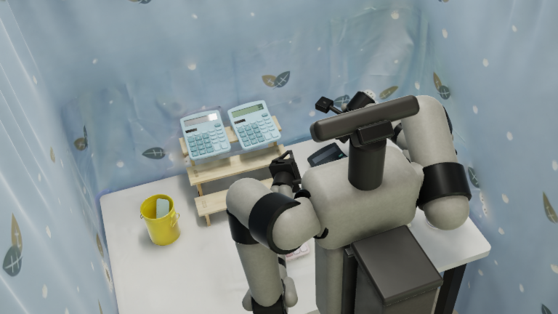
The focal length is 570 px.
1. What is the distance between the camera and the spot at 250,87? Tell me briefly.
Close to 171 cm.
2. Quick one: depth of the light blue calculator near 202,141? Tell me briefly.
Somewhere near 164 cm.
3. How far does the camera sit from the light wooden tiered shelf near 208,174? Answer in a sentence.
I'd estimate 165 cm.
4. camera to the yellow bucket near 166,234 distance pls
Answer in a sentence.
The depth is 159 cm.
